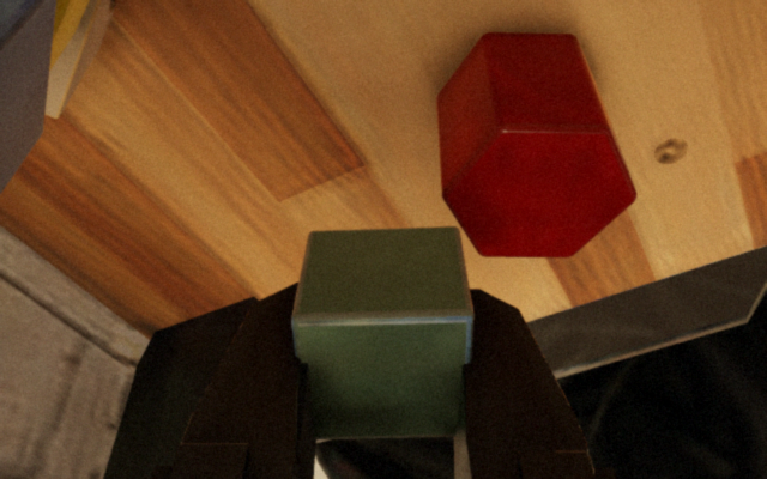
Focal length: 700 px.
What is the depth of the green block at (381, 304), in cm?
12.7
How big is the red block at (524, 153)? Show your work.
Actual size ≈ 5.5 cm
Edge pixels: (481, 35), (562, 257)
Size in pixels = √((562 − 481)² + (257 − 35)²) = 236 px
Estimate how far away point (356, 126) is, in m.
0.19
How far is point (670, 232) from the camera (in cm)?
21.5
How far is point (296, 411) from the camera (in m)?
0.11
